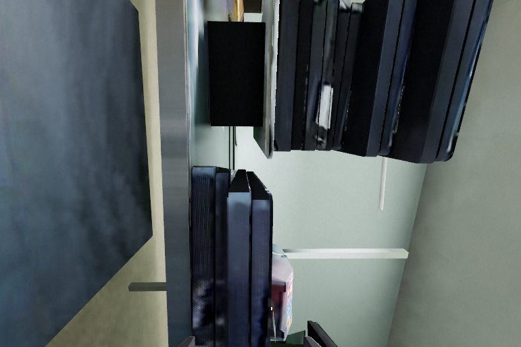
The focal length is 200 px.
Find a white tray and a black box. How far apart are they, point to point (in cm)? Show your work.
White tray: pixel (269, 10), depth ≈ 20.0 cm
Black box: pixel (246, 57), depth ≈ 23.7 cm
Gap across the image ≈ 3.3 cm
Depth gap = 23.7 - 20.0 = 3.7 cm
Straight-line distance = sqrt(gap across the image^2 + depth gap^2) = sqrt(3.3^2 + 3.7^2) = 5.0 cm
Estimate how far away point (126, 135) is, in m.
0.311
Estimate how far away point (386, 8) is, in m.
0.174
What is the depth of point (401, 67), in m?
0.184
